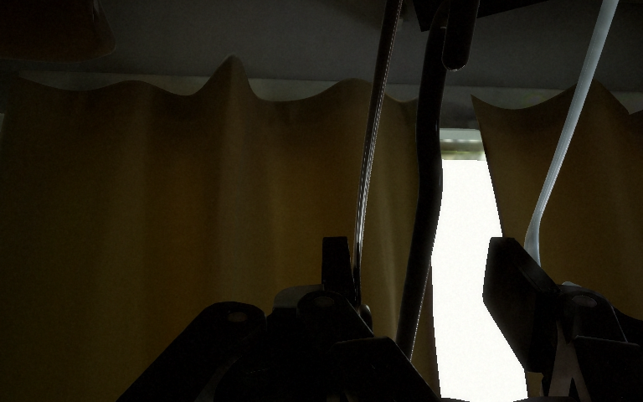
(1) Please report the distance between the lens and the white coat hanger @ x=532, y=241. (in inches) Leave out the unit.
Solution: 15.3
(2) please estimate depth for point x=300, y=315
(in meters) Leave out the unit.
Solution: 0.121
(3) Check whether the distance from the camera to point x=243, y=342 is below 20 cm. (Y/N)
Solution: Y
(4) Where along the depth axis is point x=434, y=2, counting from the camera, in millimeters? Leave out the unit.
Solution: 1532
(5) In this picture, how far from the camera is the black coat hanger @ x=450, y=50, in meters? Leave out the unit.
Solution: 0.129
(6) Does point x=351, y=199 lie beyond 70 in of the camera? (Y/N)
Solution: N
